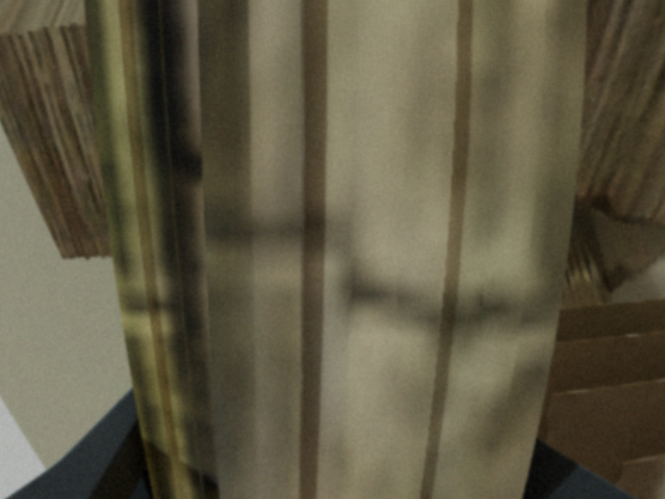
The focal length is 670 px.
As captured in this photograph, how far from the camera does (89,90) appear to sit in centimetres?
57.7

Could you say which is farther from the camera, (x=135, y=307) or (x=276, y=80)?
(x=135, y=307)

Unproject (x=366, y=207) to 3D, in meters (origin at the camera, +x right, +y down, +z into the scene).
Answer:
(0.002, -0.003, 0.047)

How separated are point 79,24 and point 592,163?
1.371ft

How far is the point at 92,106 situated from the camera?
0.590m

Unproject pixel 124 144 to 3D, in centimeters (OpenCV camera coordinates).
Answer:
(-2.3, -1.1, 7.0)

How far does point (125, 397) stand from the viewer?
99 mm

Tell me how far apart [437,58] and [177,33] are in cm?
3.4

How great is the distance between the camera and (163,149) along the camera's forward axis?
7.2 centimetres

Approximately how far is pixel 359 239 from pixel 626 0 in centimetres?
33.4

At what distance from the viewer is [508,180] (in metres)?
0.048

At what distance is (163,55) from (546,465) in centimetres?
6.3

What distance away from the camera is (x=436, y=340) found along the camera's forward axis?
0.167 feet

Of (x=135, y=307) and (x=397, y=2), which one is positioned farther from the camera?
(x=135, y=307)

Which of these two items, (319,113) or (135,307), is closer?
(319,113)

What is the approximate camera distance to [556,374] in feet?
0.894

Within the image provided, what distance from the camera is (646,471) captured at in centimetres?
16.5

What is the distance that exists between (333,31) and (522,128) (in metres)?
0.015

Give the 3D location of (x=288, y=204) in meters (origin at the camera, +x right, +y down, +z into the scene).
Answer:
(-0.003, -0.003, 0.045)

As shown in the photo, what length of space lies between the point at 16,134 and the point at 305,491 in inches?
25.44

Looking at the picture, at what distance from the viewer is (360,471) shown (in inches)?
2.15
